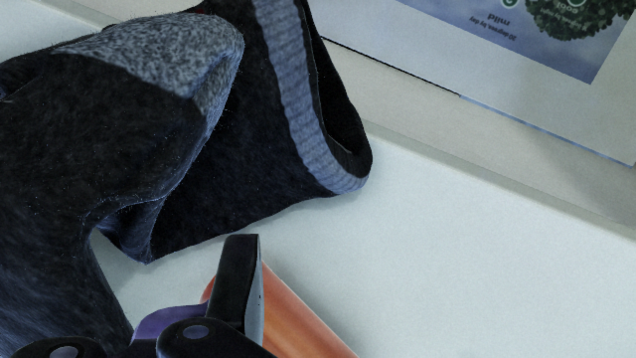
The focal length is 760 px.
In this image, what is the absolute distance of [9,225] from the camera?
0.22 meters

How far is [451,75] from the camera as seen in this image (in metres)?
0.43

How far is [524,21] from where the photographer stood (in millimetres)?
419

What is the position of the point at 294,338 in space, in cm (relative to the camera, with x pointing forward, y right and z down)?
(27.1, -0.8, 5.7)

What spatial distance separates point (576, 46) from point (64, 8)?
28.6 centimetres

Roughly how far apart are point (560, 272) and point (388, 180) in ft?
0.26

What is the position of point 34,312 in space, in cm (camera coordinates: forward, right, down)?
(22.9, -8.5, 4.0)

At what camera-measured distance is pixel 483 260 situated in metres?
0.29

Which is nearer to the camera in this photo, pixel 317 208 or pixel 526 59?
pixel 317 208

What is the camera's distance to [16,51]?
25.6 centimetres

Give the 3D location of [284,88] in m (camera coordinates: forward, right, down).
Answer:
(0.246, -0.011, -0.029)

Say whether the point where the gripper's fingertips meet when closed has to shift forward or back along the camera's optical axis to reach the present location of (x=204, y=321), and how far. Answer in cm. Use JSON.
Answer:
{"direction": "back", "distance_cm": 5.7}

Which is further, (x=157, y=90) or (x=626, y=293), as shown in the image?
(x=626, y=293)

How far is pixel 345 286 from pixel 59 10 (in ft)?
0.47

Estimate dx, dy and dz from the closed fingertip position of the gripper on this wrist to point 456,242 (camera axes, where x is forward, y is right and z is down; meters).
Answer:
(0.111, 0.021, 0.009)

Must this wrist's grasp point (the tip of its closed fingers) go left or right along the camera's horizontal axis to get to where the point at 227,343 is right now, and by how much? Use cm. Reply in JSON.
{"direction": "left", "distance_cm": 4.5}

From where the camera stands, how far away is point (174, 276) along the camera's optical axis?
0.29 metres

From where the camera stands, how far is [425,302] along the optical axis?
0.30 meters

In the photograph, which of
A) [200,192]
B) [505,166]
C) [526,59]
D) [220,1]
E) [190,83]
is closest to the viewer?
[190,83]

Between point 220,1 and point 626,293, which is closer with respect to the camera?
point 220,1

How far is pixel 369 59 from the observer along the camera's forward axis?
43.1cm

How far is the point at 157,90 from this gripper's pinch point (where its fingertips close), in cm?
9.6

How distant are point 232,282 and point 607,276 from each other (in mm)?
202

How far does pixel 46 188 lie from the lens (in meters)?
0.22

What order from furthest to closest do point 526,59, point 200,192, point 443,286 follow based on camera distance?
point 526,59 > point 443,286 > point 200,192

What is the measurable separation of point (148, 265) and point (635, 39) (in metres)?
0.30

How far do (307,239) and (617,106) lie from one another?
0.797 feet
